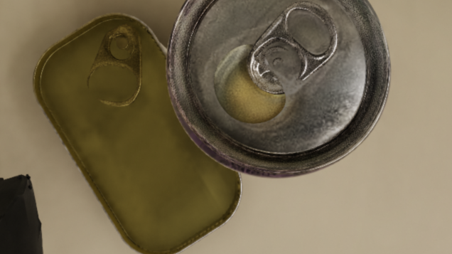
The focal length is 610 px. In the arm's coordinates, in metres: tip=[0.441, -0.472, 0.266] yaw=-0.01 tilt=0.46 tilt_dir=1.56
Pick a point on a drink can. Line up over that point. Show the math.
Drink can: pixel (318, 75)
Going straight down, the gripper lands at: (273, 170)
Gap right in the image: about 0.011 m
Gap up in the image: about 0.031 m
Image right, in the arm's axes = (cos(yaw), sin(yaw)) = (cos(-0.01), sin(-0.01)) = (1.000, -0.010)
Image up, in the arm's axes = (-sin(yaw), cos(yaw)) = (0.010, 1.000)
Move = gap right * image right + gap up * image up = 0.011 * (1.000, -0.010) + 0.031 * (0.010, 1.000) = (0.011, 0.031) m
New position = tip + move = (0.441, -0.472) + (0.011, 0.031) = (0.452, -0.441) m
Distance to move = sqrt(0.011^2 + 0.031^2) = 0.033 m
Lined up before moving (within 0.02 m)? 0.033 >= 0.02, so no
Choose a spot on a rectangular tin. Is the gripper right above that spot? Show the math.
Rectangular tin: pixel (81, 89)
Going straight down, the gripper lands at: (273, 170)
Gap right in the image: about -0.080 m
Gap up in the image: about 0.036 m
Image right, in the arm's axes = (cos(yaw), sin(yaw)) = (cos(-0.01), sin(-0.01)) = (1.000, -0.010)
Image up, in the arm's axes = (-sin(yaw), cos(yaw)) = (0.010, 1.000)
Move = gap right * image right + gap up * image up = -0.080 * (1.000, -0.010) + 0.036 * (0.010, 1.000) = (-0.080, 0.037) m
New position = tip + move = (0.441, -0.472) + (-0.080, 0.037) = (0.361, -0.435) m
Distance to move = sqrt((-0.080)^2 + 0.037^2) = 0.088 m
Lined up (within 0.02 m)? 0.088 >= 0.02, so no
